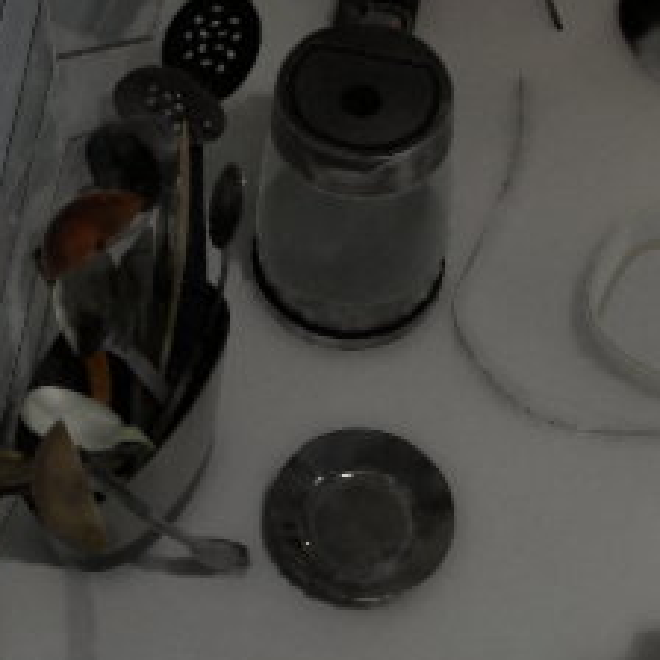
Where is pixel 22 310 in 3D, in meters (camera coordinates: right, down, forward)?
(-0.208, -0.013, 1.066)

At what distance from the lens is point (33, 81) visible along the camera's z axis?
0.950m

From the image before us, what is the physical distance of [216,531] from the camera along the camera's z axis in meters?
1.186

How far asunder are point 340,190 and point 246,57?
0.113m

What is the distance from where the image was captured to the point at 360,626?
1156 mm

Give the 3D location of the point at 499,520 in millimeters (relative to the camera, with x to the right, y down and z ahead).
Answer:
(124, 139, 1203)

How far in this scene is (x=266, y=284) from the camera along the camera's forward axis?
1.276 m

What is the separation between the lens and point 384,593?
114.8 centimetres

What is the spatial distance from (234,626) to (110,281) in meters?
0.265

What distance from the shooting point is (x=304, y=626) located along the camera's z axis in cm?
115.4

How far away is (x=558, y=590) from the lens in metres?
1.178

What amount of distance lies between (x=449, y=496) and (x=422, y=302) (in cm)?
16.7

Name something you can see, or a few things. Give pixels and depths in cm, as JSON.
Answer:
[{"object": "glass kettle", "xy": [369, 163], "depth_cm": 107.4}, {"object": "black slotted spoon", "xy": [184, 22], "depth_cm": 103.2}]

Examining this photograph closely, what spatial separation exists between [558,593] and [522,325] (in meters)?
0.222

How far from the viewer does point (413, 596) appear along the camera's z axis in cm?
117.0
